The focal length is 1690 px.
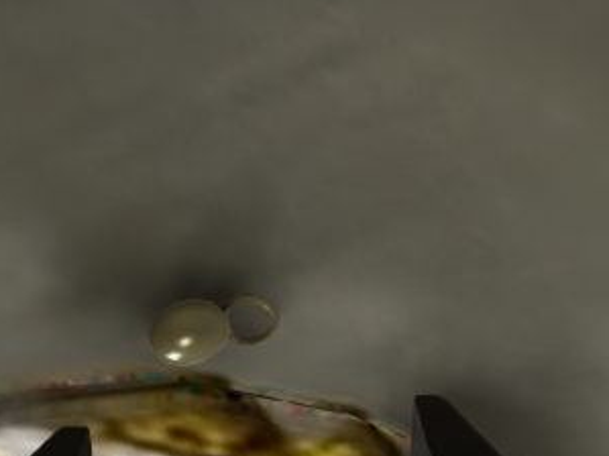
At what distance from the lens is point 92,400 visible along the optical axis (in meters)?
0.197

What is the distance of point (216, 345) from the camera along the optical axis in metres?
0.190

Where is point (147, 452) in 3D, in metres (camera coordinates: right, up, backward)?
(-0.018, -0.026, -0.199)

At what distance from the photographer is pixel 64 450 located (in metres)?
0.157

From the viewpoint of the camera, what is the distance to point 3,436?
7.80 inches

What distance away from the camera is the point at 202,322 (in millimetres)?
188

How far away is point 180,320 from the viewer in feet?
0.617

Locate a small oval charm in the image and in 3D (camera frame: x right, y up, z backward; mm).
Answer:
[192, 326], at (-12, -11, -188)

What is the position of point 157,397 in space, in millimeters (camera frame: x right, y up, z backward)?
(-17, -20, -196)

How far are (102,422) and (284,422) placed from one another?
0.021 metres

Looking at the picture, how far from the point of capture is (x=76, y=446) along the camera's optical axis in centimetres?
15.9

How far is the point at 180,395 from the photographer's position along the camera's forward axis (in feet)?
0.643
